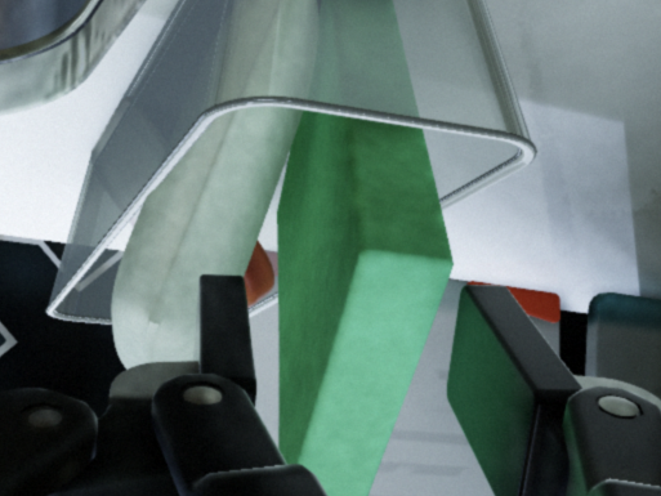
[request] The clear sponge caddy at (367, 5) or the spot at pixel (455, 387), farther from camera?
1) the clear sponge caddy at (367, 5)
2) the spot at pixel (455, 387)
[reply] 1
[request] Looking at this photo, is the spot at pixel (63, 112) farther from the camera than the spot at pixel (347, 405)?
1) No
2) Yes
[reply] 2
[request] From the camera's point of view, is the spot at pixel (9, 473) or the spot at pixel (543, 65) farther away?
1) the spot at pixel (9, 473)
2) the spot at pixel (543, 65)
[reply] 2
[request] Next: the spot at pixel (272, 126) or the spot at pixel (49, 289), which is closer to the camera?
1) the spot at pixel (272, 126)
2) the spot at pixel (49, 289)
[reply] 1
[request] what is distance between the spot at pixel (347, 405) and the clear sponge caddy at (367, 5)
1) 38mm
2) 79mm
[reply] 2
